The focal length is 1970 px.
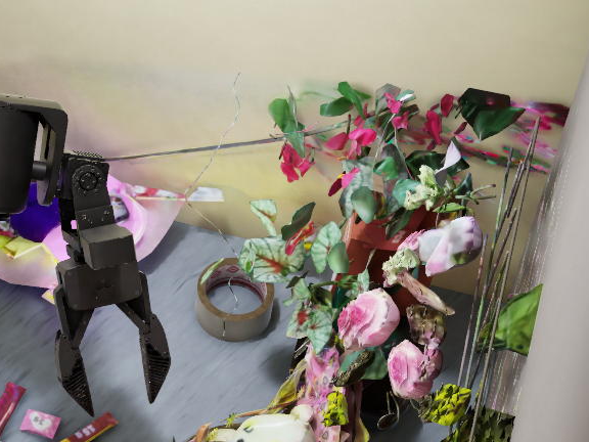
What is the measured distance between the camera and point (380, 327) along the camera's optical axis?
1926mm

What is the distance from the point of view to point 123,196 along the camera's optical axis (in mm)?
2375

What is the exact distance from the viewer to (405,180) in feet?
6.903

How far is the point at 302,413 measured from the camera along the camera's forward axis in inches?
79.47

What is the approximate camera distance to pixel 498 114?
201.5cm

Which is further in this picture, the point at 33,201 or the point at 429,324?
the point at 33,201

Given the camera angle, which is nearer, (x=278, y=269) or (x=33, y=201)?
(x=278, y=269)

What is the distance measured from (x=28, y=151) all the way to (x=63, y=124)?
4.7 cm

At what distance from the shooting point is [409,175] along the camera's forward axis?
85.72 inches

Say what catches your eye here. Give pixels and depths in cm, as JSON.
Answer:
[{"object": "pink candy", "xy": [46, 429], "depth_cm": 224.3}, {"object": "pink paper", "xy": [142, 217], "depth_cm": 237.9}, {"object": "magenta snack packet", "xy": [8, 403], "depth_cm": 225.8}]

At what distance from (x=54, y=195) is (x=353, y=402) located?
1.229 ft

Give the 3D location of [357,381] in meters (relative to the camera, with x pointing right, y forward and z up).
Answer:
(0.065, 2.038, -0.165)

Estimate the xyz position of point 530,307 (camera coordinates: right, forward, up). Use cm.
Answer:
(22.5, 188.2, -8.2)

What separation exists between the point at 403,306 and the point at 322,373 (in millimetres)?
294

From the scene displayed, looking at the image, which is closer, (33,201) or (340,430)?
(340,430)

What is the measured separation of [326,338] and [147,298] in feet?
0.655

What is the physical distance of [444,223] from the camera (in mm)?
2013

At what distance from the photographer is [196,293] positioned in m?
2.345
